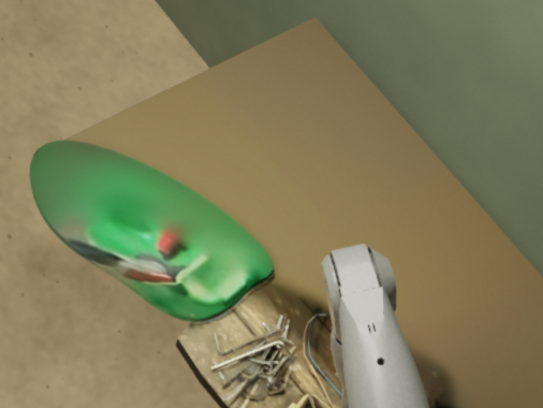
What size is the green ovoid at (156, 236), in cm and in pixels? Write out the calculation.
Real span ≈ 58.9 cm
Edge pixels: (35, 152), (243, 297)
Span in pixels = √((243 - 35)² + (297 - 152)²) = 254 px
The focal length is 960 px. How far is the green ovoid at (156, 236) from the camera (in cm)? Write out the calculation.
Depth = focal length × real span / span in pixels = 960 × 58.9 / 254 = 222.6 cm
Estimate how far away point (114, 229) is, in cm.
212.6
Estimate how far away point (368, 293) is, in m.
1.425
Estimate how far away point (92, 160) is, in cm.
221.7
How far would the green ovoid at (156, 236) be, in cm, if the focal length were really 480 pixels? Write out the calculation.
Depth = focal length × real span / span in pixels = 480 × 58.9 / 254 = 111.3 cm
